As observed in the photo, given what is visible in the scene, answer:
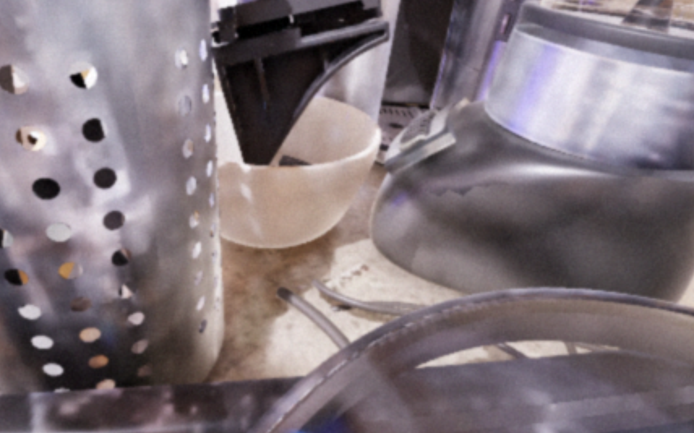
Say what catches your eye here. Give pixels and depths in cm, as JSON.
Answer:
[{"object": "metal utensil holder", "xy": [85, 2], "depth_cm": 8.7}]

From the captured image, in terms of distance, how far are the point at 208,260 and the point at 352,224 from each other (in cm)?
17.9

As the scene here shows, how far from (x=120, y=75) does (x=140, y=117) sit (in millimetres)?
13

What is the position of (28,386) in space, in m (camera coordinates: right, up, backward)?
(-0.116, -0.062, -0.134)

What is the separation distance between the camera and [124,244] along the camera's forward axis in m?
0.12

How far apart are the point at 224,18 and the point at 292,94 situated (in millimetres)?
60

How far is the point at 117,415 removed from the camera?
0.11 meters

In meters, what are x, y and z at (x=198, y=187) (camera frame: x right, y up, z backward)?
(-0.055, 0.011, -0.143)

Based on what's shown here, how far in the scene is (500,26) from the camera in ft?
1.27

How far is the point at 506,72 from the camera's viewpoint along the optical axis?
0.839 ft

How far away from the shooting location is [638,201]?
0.22 metres

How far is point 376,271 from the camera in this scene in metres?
0.29

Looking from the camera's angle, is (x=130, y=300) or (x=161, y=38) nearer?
(x=161, y=38)

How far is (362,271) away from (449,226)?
6.7cm

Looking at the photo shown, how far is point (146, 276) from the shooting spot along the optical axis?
133 mm

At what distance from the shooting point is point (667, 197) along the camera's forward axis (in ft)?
0.73

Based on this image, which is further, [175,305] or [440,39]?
[440,39]

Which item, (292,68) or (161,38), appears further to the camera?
(292,68)
